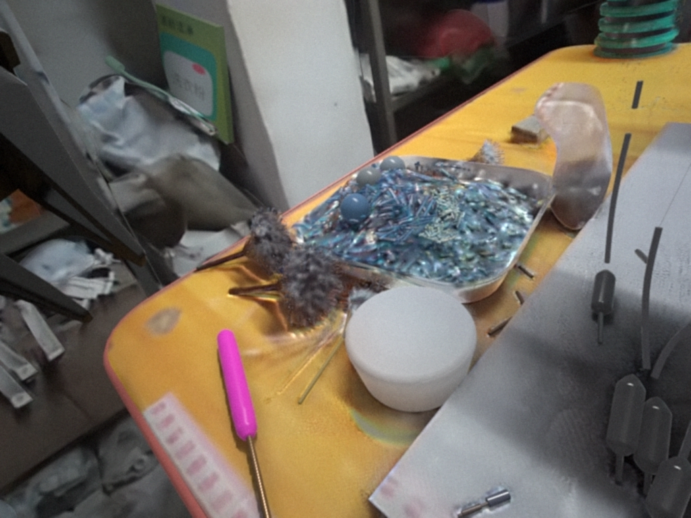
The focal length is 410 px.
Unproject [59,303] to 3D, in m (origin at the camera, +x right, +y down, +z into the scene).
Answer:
(-0.106, 0.017, 0.150)

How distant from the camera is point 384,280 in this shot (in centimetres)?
21.9

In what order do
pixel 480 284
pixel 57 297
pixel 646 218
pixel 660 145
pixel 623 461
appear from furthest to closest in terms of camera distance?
pixel 660 145 → pixel 646 218 → pixel 480 284 → pixel 57 297 → pixel 623 461

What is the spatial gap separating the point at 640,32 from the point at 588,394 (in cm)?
49.8

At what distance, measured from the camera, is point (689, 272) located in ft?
0.587

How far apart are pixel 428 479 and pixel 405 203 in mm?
152

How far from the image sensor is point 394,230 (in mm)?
222

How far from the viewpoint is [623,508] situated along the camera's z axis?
0.376 feet

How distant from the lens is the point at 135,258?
17.4cm

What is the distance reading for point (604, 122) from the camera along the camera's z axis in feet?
0.755

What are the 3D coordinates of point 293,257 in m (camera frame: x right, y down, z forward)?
(-0.029, -0.001, 0.224)

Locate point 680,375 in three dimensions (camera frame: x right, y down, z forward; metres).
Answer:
(0.117, 0.041, 0.142)

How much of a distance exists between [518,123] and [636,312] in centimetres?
22.6

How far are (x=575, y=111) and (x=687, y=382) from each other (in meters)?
0.166

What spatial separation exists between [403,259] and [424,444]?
0.325 feet

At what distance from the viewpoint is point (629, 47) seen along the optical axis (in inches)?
18.22

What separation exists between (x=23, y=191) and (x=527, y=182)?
0.283 meters

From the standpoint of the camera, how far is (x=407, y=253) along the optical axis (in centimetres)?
21.6

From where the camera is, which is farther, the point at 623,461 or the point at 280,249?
the point at 280,249

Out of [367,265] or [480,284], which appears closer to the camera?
[480,284]

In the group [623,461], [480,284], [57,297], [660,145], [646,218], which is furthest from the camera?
[660,145]

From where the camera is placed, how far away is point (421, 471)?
0.132 meters

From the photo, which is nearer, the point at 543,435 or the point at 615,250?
the point at 543,435
